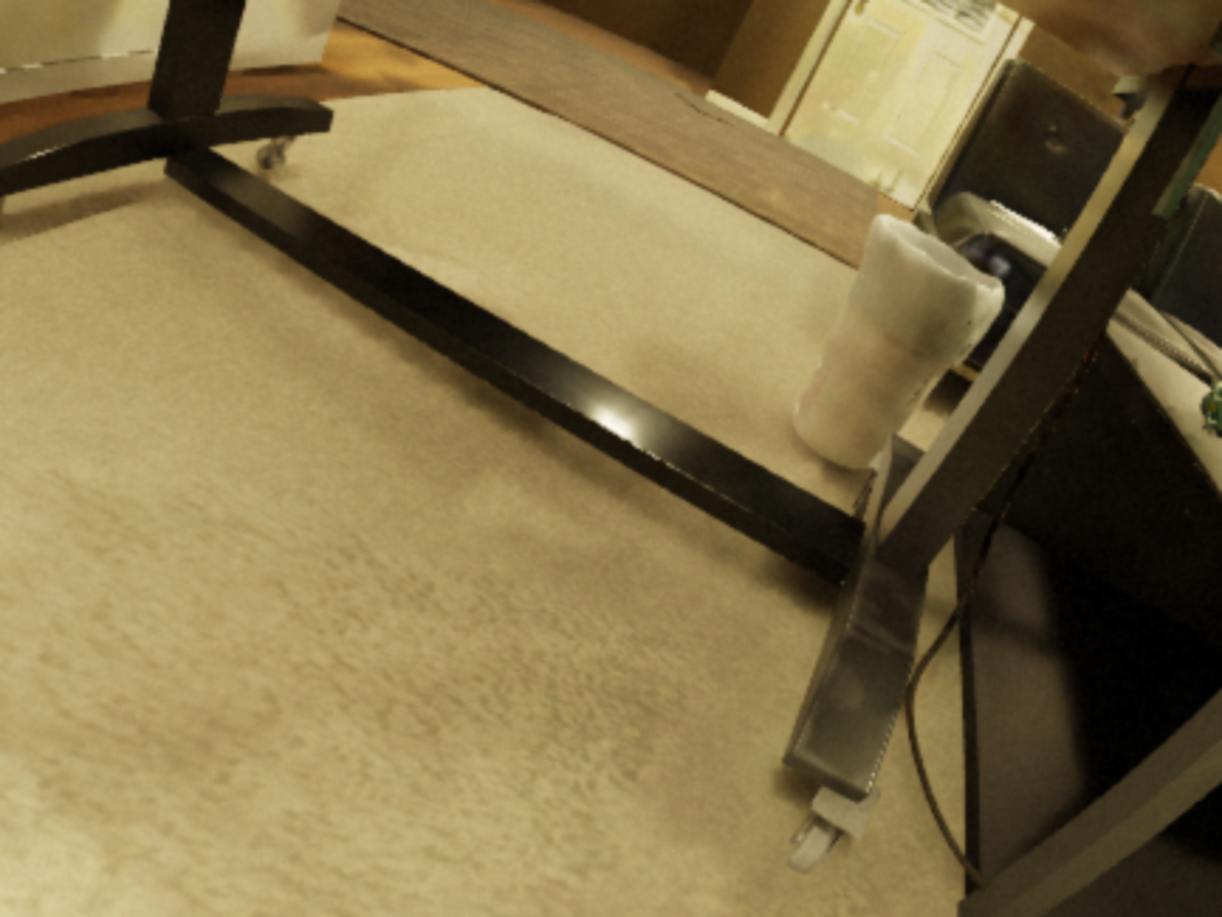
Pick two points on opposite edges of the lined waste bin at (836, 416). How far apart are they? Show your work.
True span ≈ 37.2 cm
Opposite edges: (838, 462), (946, 245)
Span in the image = √((946 − 838)² + (462 − 245)²) = 242 px
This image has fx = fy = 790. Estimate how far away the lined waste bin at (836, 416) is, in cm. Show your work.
Depth = focal length × true span ÷ span in the image = 790 × 37.2 ÷ 242 = 121.4 cm
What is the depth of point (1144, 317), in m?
1.500
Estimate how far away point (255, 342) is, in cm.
80.9
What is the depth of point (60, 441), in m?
0.558
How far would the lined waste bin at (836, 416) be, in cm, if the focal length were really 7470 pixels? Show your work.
Depth = focal length × true span ÷ span in the image = 7470 × 37.2 ÷ 242 = 1148.3 cm
